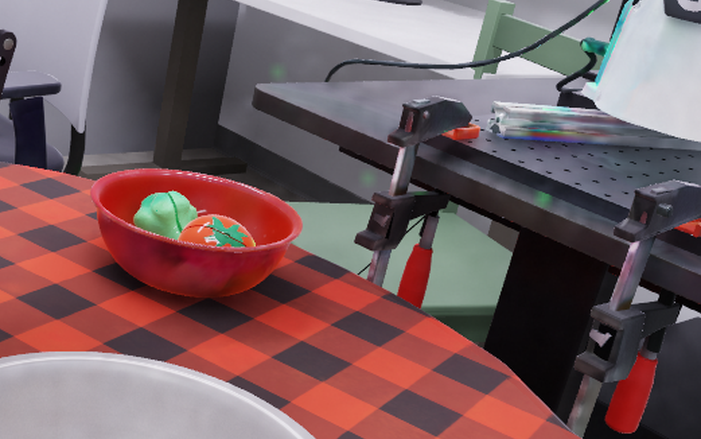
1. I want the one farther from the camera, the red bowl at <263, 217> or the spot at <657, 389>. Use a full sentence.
Of the pair the red bowl at <263, 217> and the spot at <657, 389>, the one farther out is the spot at <657, 389>.
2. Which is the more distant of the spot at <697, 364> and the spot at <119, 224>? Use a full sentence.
Comparing the spot at <697, 364> with the spot at <119, 224>, the object at greater depth is the spot at <697, 364>.
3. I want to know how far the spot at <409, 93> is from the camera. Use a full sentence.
The spot at <409, 93> appears at a camera distance of 109.8 cm.
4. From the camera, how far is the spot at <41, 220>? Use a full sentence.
The spot at <41, 220> is at a depth of 81.4 cm.
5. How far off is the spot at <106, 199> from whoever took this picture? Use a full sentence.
Looking through the camera, the spot at <106, 199> is about 77.8 cm away.
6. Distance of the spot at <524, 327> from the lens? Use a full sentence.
Measured from the camera, the spot at <524, 327> is 88.9 cm away.
